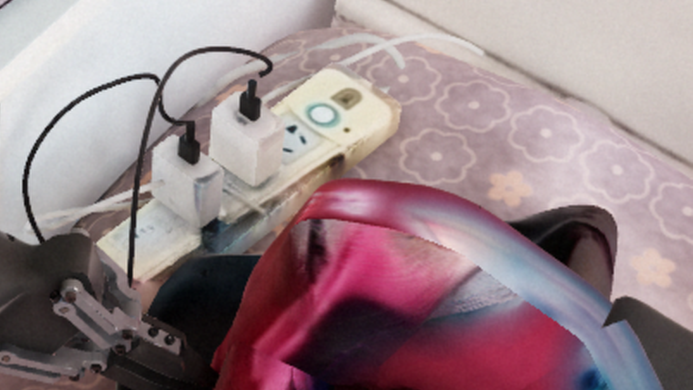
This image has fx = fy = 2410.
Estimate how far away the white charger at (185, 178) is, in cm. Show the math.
Real span ≈ 5.4 cm
Endpoints: (162, 141), (211, 220)
Apparent span = √((211 − 162)² + (220 − 141)²) = 93 px
Distance = focal length × real span / apparent span = 2410 × 5.4 / 93 = 139.9 cm
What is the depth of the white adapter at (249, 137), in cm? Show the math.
Real span ≈ 5.3 cm
Endpoints: (220, 103), (276, 170)
Apparent span = √((276 − 220)² + (170 − 103)²) = 87 px
Distance = focal length × real span / apparent span = 2410 × 5.3 / 87 = 146.8 cm
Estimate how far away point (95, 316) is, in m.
1.15
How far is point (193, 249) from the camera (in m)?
1.39
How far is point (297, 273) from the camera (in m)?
1.12
